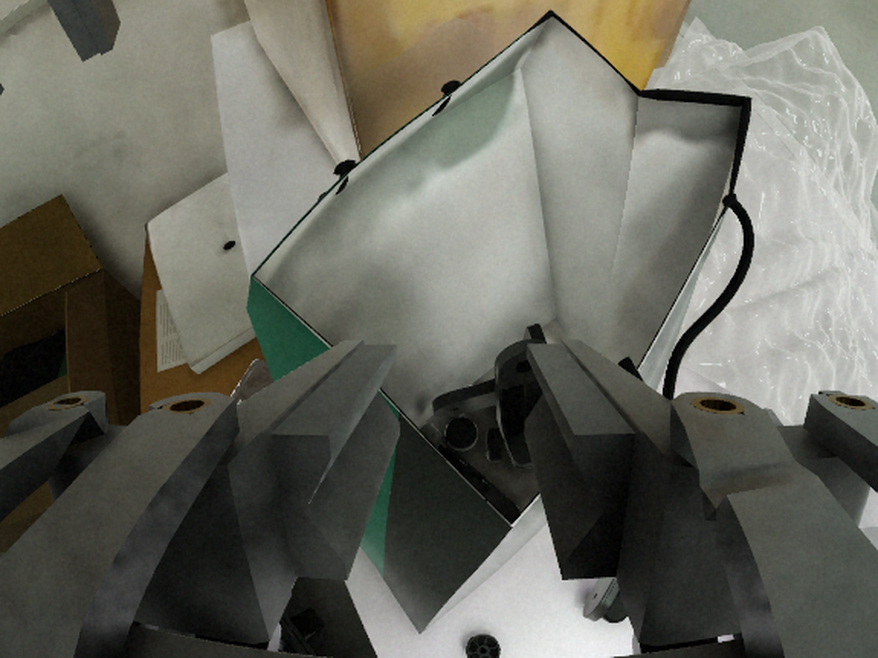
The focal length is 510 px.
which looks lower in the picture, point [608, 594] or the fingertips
point [608, 594]
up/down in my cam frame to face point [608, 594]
down
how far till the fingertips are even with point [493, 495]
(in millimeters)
approximately 188 mm
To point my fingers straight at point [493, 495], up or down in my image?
down
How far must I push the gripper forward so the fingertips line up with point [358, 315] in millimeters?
approximately 156 mm
